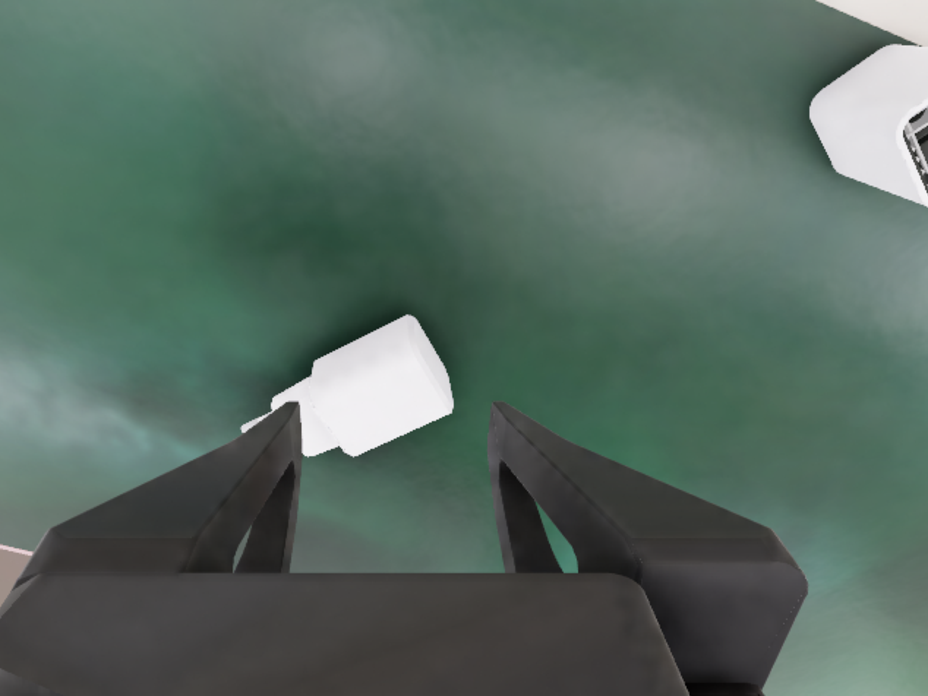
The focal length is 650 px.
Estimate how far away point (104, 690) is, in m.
0.063
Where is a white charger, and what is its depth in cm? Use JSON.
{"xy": [397, 364], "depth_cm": 25.1}
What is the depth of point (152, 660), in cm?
6.5
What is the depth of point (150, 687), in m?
0.063
